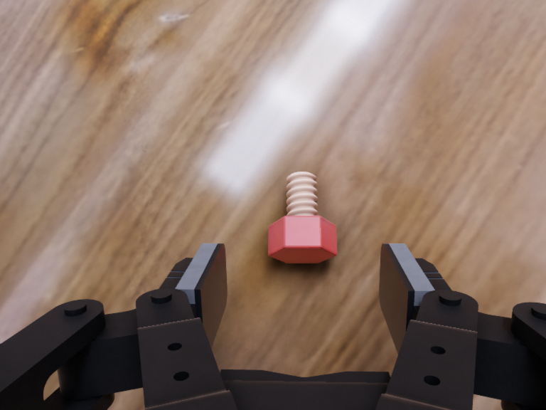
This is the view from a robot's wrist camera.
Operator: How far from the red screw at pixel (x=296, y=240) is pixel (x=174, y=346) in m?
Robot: 0.090 meters
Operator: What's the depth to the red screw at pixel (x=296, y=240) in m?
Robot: 0.171 meters
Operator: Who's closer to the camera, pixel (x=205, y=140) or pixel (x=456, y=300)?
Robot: Pixel (x=456, y=300)
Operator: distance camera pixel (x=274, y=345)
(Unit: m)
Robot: 0.191 meters
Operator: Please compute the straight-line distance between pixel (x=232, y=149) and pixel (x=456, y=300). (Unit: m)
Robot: 0.119 meters
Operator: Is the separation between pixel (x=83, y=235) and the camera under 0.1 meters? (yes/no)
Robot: No
